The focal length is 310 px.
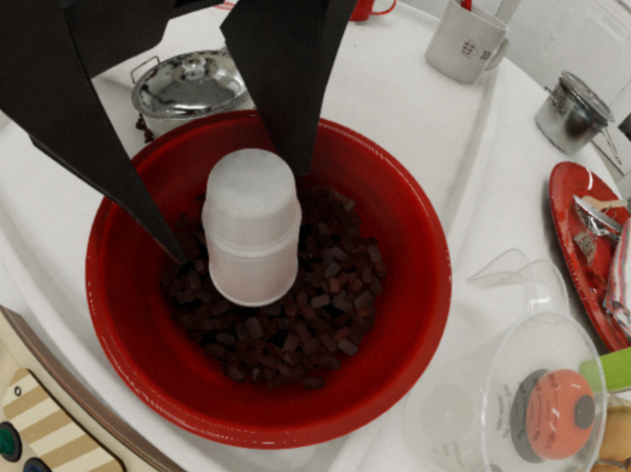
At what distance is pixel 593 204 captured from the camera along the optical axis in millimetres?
273

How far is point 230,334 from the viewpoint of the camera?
14.6 centimetres

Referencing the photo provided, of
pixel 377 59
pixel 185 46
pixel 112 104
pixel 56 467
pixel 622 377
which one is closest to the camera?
pixel 56 467

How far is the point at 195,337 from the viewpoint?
137 mm

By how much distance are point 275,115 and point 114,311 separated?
0.102 meters

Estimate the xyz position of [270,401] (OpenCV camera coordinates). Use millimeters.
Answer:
(-19, 69, 114)

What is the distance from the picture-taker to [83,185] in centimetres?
18.3

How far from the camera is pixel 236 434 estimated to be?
0.085 meters

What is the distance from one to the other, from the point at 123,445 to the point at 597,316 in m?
0.342

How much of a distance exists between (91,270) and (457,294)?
209 mm

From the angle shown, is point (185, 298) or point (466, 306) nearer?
point (185, 298)

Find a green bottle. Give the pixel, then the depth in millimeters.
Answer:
(618, 377), 129 millimeters

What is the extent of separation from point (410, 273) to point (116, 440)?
16.2cm

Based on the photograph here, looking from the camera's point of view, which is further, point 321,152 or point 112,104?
point 112,104

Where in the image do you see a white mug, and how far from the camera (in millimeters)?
(450, 54), 311 millimeters

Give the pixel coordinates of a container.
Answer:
(245, 228)

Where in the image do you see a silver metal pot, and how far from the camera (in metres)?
(580, 101), 0.253 metres

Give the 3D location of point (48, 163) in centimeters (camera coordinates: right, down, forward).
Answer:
(-22.7, -6.8, 18.8)

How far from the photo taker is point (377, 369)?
0.387 ft

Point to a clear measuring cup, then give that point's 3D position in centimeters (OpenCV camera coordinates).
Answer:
(509, 410), at (11.6, 10.1, 13.5)

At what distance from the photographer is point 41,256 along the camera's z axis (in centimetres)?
14.9

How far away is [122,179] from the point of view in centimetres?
6.2
